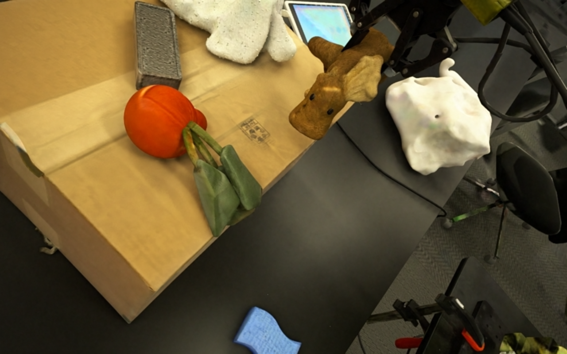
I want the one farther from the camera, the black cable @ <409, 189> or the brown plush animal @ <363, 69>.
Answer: Looks like the black cable.
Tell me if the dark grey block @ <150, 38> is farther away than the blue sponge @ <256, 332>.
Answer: Nope
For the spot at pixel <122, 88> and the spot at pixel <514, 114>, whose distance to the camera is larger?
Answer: The spot at pixel <514, 114> is the more distant one.
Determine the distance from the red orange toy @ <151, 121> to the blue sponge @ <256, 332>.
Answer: About 41.4 cm apart.
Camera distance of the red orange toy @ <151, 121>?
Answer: That's 32.8 cm.
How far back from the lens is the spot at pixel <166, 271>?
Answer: It's 32.8 cm away.
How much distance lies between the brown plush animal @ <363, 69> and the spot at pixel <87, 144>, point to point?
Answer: Around 30.4 cm.
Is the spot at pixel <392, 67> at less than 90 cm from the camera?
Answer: Yep
